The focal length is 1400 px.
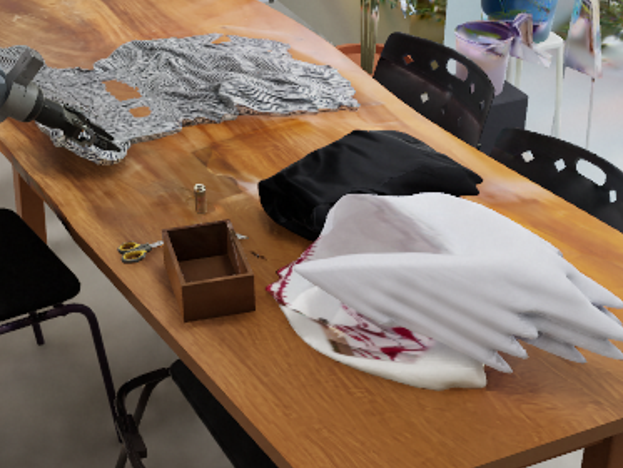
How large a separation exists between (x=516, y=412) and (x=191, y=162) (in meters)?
1.033

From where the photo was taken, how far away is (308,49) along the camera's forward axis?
358.8 centimetres

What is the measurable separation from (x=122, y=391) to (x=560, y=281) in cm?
97.1

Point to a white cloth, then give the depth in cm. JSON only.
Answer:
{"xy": [343, 298], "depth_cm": 244.3}

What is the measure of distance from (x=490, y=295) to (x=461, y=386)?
0.163 meters

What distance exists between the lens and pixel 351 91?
10.970 ft

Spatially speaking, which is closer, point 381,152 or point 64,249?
point 381,152

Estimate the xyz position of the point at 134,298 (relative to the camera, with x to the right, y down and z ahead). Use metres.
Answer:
(-0.331, 0.120, 2.616)

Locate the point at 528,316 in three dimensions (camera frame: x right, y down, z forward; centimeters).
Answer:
(36.2, 13.8, 235.7)

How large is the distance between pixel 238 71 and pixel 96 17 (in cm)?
53.2

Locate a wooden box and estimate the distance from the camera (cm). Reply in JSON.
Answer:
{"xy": [214, 251], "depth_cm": 270.1}

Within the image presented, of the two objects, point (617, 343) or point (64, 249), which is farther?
point (64, 249)

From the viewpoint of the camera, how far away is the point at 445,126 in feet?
11.779

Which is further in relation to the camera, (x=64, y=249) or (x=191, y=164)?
(x=64, y=249)

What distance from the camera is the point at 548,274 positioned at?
2363mm

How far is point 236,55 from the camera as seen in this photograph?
3.437 metres

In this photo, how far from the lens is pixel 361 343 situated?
8.085ft

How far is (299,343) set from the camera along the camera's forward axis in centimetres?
247.9

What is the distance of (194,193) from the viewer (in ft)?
9.311
